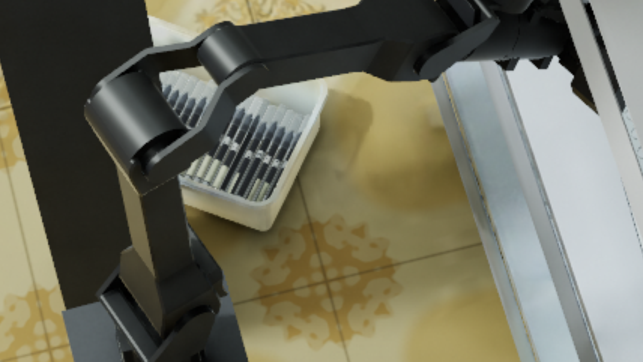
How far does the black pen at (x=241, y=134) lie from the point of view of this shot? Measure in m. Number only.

3.99

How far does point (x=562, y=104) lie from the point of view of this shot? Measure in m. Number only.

3.17

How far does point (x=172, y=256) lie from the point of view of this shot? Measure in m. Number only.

2.89

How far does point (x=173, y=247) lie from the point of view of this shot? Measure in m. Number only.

2.88

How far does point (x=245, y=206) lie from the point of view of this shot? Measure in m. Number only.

3.89

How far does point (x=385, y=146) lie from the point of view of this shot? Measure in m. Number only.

4.01

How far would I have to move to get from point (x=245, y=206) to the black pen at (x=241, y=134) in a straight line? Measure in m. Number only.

0.12

